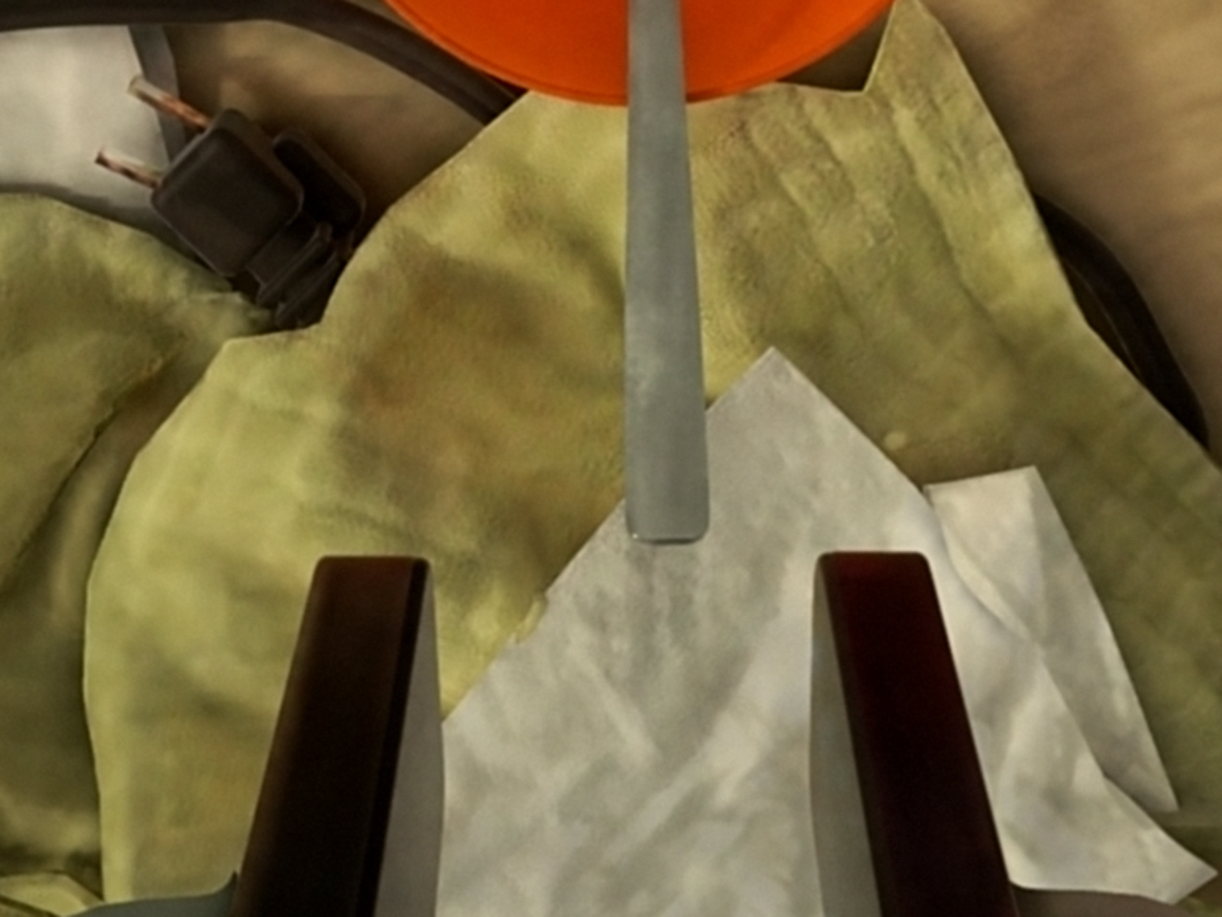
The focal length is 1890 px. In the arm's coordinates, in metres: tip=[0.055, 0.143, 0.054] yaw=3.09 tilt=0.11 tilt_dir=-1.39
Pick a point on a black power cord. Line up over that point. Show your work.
Black power cord: at (284, 7)
Where the gripper would land: (632, 186)
Offset right in the image ≈ -0.053 m
Offset up in the image ≈ -0.003 m
Image right, in the arm's axes = (cos(yaw), sin(yaw)) = (cos(3.09), sin(3.09)) = (-0.999, 0.052)
Image up, in the arm's axes = (-sin(yaw), cos(yaw)) = (-0.052, -0.999)
Move = offset right × image right + offset up × image up = -0.053 × (-0.999, 0.052) + (-0.003) × (-0.052, -0.999) = (0.053, 0.000) m
New position = tip + move = (0.055, 0.143) + (0.053, 0.000) = (0.108, 0.143) m
Distance to move = √(0.053² + 0.000²) = 0.053 m
Lined up before moving (within 0.02 m)? 0.053 ≥ 0.02, so no
